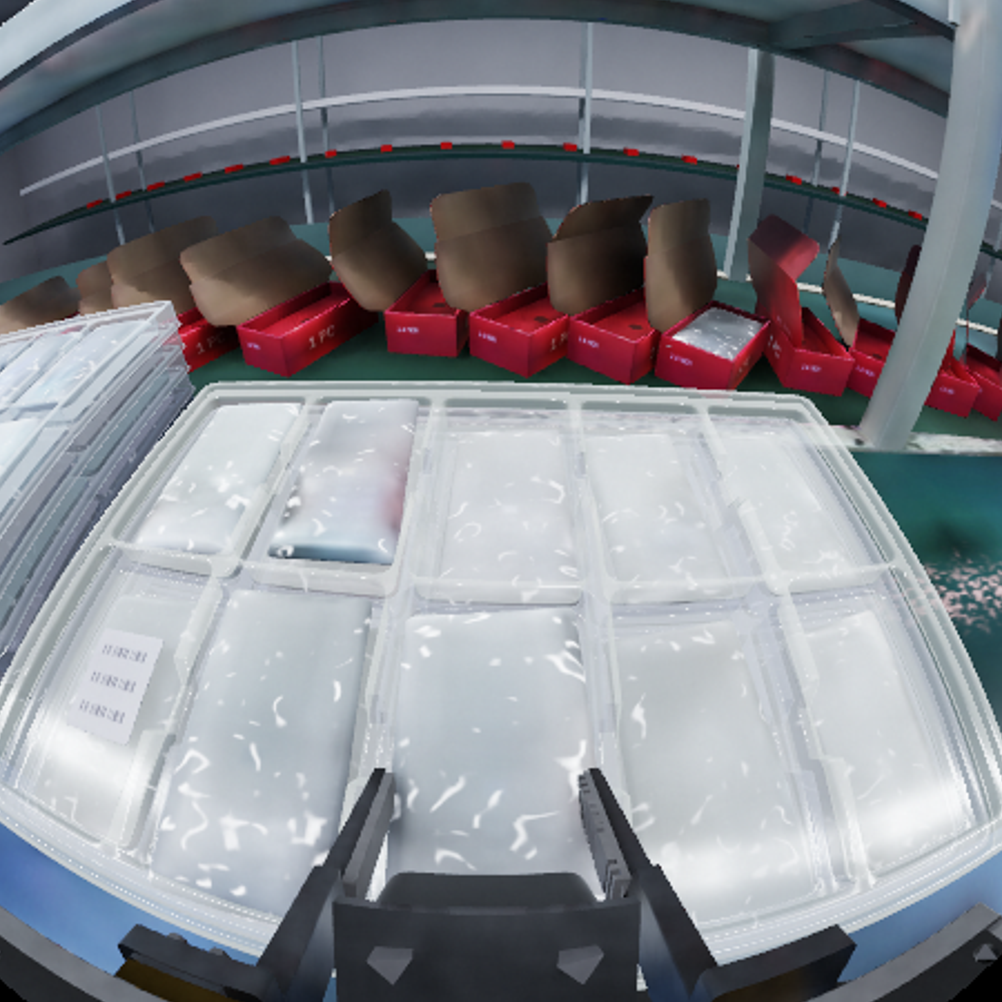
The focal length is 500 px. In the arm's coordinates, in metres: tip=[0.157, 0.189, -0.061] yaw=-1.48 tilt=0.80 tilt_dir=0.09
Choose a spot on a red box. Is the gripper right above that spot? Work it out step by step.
Red box: pixel (673, 295)
Spot straight below the gripper: (487, 795)
Error right in the picture ≈ 0.170 m
Error up in the picture ≈ 0.377 m
Picture right, in the arm's axes = (cos(yaw), sin(yaw)) = (cos(-1.48), sin(-1.48)) = (0.091, -0.996)
Picture up, in the arm's axes = (-sin(yaw), cos(yaw)) = (0.996, 0.091)
Move = error right · picture right + error up · picture up = 0.170 · (0.091, -0.996) + 0.377 · (0.996, 0.091) = (0.391, -0.135) m
Goal = tip + move = (0.157, 0.189) + (0.391, -0.135) = (0.548, 0.054) m
Length of the move = √(0.391² + (-0.135)²) = 0.414 m
Lined up (within 0.02 m)? 0.414 ≥ 0.02, so no
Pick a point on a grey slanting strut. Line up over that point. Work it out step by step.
Grey slanting strut: pixel (963, 226)
Spot straight below the gripper: (487, 795)
Error right in the picture ≈ 0.350 m
Error up in the picture ≈ 0.234 m
Picture right, in the arm's axes = (cos(yaw), sin(yaw)) = (cos(-1.48), sin(-1.48)) = (0.091, -0.996)
Picture up, in the arm's axes = (-sin(yaw), cos(yaw)) = (0.996, 0.091)
Move = error right · picture right + error up · picture up = 0.350 · (0.091, -0.996) + 0.234 · (0.996, 0.091) = (0.265, -0.327) m
Goal = tip + move = (0.157, 0.189) + (0.265, -0.327) = (0.422, -0.138) m
Length of the move = √(0.265² + (-0.327)²) = 0.421 m
Lined up to begin with (within 0.02 m)? 0.421 ≥ 0.02, so no
